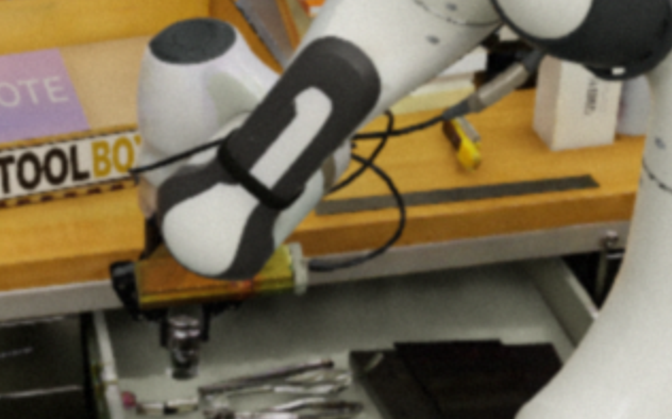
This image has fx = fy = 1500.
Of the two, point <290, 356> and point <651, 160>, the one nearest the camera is point <651, 160>.
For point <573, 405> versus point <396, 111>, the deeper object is point <396, 111>.
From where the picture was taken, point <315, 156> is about 1.03m away.
